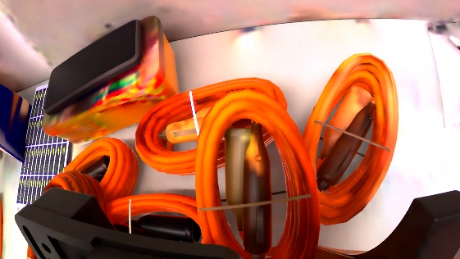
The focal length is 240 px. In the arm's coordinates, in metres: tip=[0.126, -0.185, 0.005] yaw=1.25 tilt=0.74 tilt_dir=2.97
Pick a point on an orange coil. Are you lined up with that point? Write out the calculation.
Orange coil: pixel (255, 206)
Going straight down, the gripper lands at: (256, 250)
Error right in the picture ≈ 0.001 m
Error up in the picture ≈ 0.031 m
Picture right, in the arm's axes = (cos(yaw), sin(yaw)) = (cos(1.25), sin(1.25)) = (0.315, 0.949)
Picture up, in the arm's axes = (-sin(yaw), cos(yaw)) = (-0.949, 0.315)
Move = error right · picture right + error up · picture up = 0.001 · (0.315, 0.949) + 0.031 · (-0.949, 0.315) = (-0.029, 0.011) m
New position = tip + move = (0.126, -0.185) + (-0.029, 0.011) = (0.097, -0.174) m
Length of the move = √((-0.029)² + 0.011²) = 0.031 m
Lined up (within 0.02 m)? 0.031 ≥ 0.02, so no
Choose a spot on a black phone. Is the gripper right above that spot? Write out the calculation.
Black phone: pixel (92, 66)
Going straight down, the gripper lands at: (256, 250)
Error right in the picture ≈ -0.174 m
Error up in the picture ≈ 0.157 m
Picture right, in the arm's axes = (cos(yaw), sin(yaw)) = (cos(1.25), sin(1.25)) = (0.315, 0.949)
Picture up, in the arm's axes = (-sin(yaw), cos(yaw)) = (-0.949, 0.315)
Move = error right · picture right + error up · picture up = -0.174 · (0.315, 0.949) + 0.157 · (-0.949, 0.315) = (-0.204, -0.116) m
New position = tip + move = (0.126, -0.185) + (-0.204, -0.116) = (-0.078, -0.301) m
Length of the move = √((-0.204)² + (-0.116)²) = 0.235 m
Lined up (within 0.02 m)? 0.235 ≥ 0.02, so no
